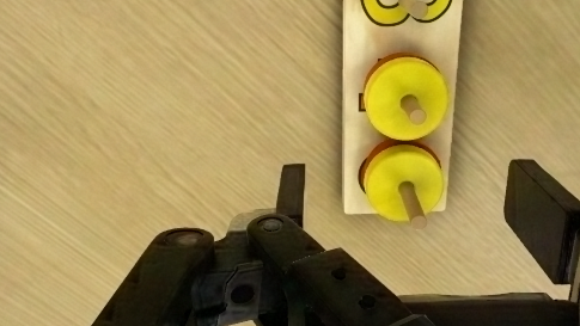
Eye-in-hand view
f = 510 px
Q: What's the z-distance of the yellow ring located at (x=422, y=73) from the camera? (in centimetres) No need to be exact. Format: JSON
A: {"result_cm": 21}
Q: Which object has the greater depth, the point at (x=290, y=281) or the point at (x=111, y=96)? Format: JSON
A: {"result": "point at (x=111, y=96)"}
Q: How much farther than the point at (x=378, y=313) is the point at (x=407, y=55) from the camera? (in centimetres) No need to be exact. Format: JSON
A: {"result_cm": 14}
